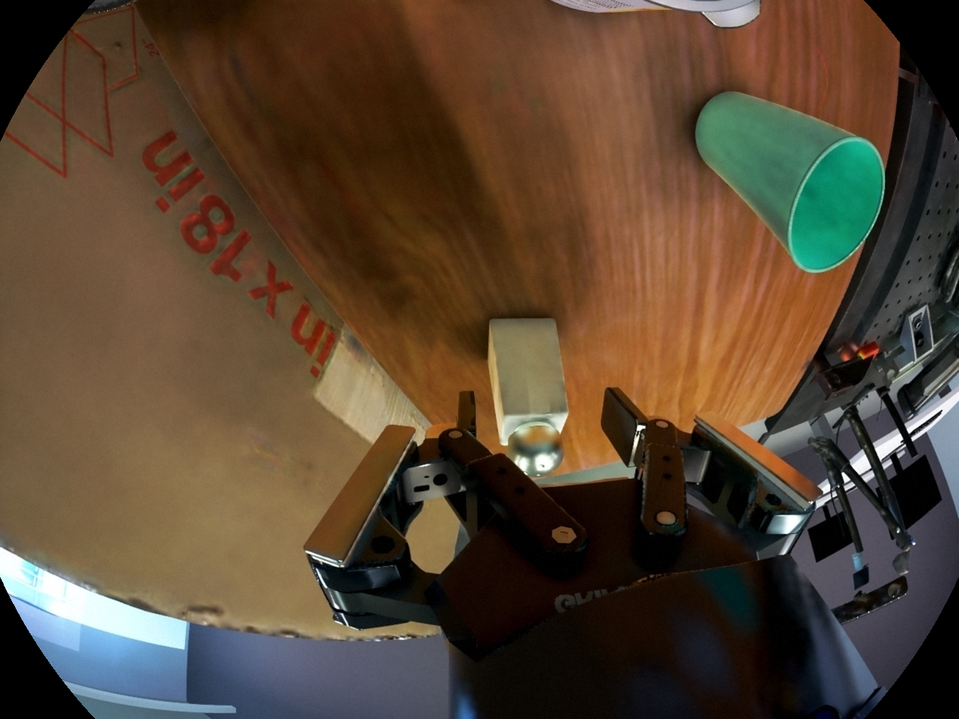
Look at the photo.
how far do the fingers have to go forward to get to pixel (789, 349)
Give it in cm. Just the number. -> 4.9
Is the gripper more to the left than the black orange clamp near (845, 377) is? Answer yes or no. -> Yes
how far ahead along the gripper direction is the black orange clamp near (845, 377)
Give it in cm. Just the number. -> 3.1
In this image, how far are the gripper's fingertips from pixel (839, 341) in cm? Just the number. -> 32.3
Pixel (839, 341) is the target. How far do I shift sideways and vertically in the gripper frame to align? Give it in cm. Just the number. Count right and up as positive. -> (31.8, 2.0)
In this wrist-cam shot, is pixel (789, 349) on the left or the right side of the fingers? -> right
